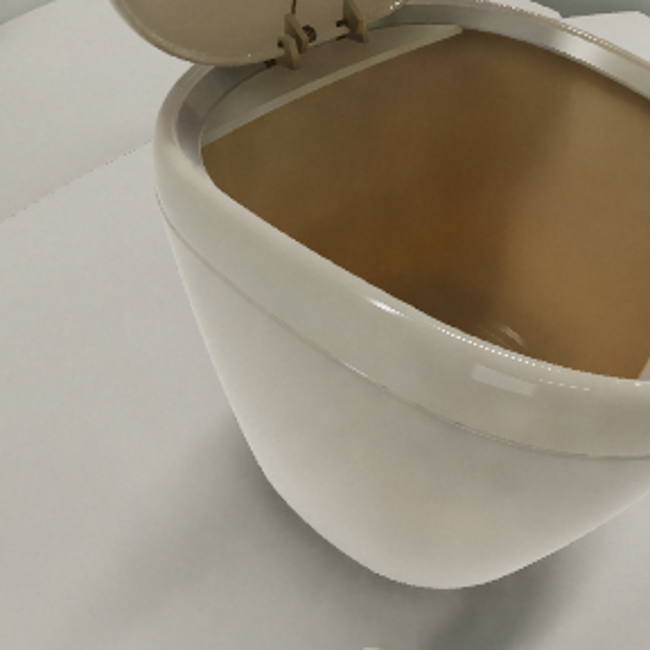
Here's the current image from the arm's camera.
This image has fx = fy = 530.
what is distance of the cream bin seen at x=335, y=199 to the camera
The cream bin seen at x=335, y=199 sits about 18.5 centimetres away.
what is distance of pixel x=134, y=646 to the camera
Pixel x=134, y=646 sits about 15.2 centimetres away.
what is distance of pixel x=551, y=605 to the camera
Pixel x=551, y=605 sits about 15.7 centimetres away.
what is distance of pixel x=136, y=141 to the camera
Pixel x=136, y=141 sits about 34.1 centimetres away.
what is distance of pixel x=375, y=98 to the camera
Pixel x=375, y=98 sits about 16.2 centimetres away.
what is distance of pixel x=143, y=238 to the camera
Pixel x=143, y=238 sits about 27.5 centimetres away.
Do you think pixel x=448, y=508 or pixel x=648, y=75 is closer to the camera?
That's pixel x=448, y=508.
